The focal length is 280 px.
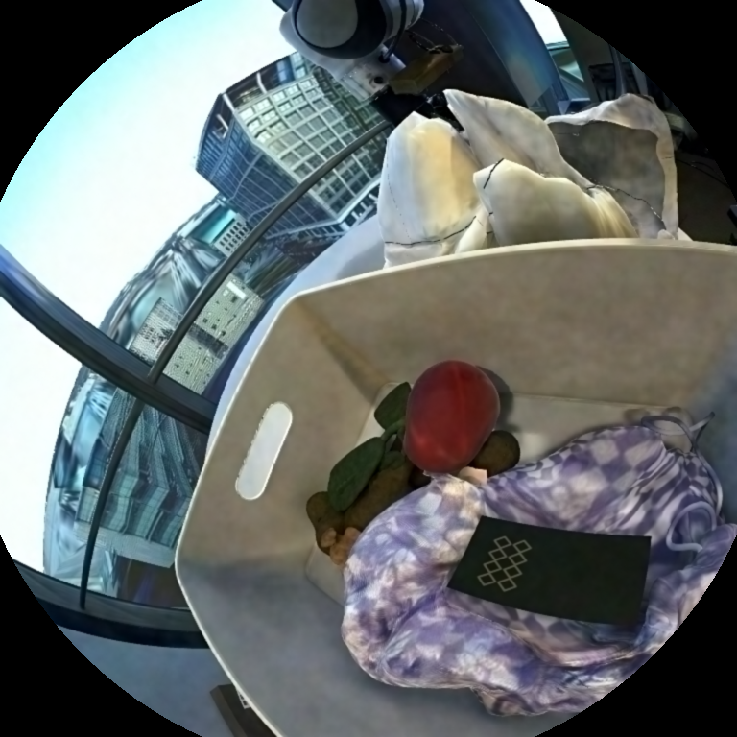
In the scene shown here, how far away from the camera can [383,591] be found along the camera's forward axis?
12.3cm

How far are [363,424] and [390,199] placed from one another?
24.8 cm

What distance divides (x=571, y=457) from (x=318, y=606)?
0.883 ft

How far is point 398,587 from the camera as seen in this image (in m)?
0.124

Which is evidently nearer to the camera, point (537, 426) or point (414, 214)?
point (414, 214)

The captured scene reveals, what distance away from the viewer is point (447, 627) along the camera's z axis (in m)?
0.092

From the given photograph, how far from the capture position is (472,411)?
0.484 ft

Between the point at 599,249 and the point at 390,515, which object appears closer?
the point at 599,249

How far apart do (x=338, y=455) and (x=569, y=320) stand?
0.871 ft

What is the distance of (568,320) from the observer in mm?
141

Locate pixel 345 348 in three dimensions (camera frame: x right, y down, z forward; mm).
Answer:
(-24, -21, 300)

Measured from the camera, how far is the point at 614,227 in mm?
100

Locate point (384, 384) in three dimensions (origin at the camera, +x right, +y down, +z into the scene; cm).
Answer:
(2.0, 2.0, 34.9)

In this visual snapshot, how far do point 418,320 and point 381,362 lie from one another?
0.104m

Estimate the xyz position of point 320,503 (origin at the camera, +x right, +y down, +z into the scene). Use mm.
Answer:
(-48, 134, 252)

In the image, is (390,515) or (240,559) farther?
(240,559)

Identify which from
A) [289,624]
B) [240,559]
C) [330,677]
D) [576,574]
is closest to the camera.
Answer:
[576,574]

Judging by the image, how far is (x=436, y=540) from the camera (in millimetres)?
131

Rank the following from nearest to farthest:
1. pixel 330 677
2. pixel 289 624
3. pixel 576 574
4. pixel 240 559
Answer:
1. pixel 576 574
2. pixel 330 677
3. pixel 289 624
4. pixel 240 559

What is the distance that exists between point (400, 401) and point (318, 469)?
12.2 cm

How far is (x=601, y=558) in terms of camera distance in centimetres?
7.1

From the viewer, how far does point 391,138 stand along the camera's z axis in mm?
148

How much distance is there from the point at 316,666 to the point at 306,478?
19.1 centimetres
